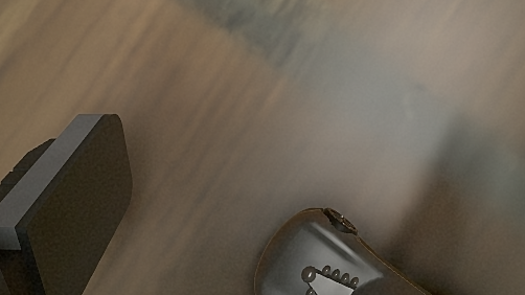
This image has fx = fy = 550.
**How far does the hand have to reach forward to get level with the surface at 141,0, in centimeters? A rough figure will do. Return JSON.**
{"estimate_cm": 6}

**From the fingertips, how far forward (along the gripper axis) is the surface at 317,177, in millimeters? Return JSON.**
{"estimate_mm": 32}

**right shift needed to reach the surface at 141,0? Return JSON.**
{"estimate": false}

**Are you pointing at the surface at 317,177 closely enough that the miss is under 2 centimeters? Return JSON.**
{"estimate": false}

